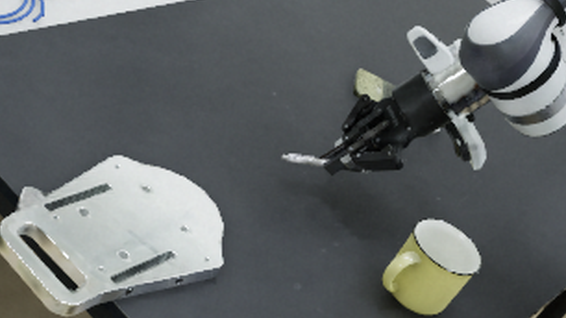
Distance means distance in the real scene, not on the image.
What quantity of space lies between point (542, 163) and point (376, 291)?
57.2 centimetres

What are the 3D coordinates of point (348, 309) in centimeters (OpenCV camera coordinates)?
(7.8, 18.0, 134.9)

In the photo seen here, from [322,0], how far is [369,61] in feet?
0.537

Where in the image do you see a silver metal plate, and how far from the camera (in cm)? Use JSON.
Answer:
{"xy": [137, 207], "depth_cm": 128.5}

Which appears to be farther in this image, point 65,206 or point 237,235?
point 237,235

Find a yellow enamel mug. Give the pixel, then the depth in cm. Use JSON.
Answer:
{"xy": [431, 254], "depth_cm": 144.6}

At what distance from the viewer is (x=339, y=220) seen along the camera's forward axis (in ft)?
4.844

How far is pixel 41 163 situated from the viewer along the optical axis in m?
1.297

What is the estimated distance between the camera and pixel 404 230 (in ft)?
5.013

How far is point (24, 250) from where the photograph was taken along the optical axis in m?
1.156

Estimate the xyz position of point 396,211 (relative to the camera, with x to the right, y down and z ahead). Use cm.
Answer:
(15.7, 7.3, 155.3)

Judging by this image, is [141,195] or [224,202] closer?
[141,195]

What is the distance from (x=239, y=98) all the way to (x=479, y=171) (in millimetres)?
410

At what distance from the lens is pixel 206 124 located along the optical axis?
4.935 ft

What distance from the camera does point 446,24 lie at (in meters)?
2.098

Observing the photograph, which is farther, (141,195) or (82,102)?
(82,102)

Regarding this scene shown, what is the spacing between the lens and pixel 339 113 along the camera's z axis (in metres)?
1.682

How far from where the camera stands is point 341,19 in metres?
1.919

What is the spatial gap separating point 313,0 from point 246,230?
0.663 m
